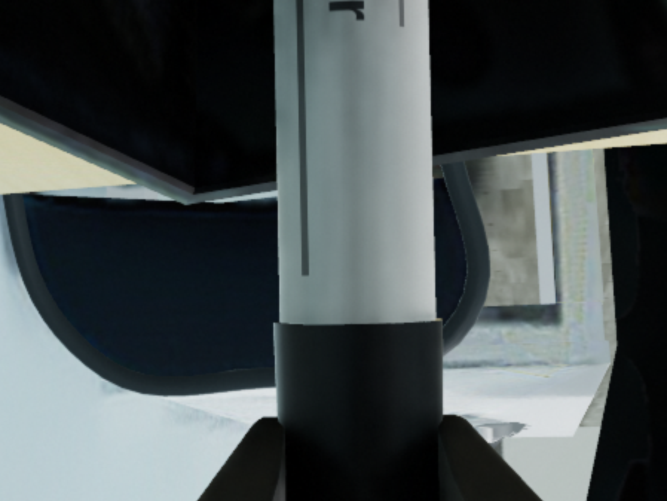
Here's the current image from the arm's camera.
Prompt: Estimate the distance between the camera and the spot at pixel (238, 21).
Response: 0.168 m

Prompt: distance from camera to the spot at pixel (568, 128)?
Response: 0.142 m

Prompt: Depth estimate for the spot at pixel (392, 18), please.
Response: 0.106 m

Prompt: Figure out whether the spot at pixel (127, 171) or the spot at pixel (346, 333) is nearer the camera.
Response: the spot at pixel (346, 333)

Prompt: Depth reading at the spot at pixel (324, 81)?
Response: 0.106 m

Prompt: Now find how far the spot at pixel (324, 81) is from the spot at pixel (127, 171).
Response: 0.057 m

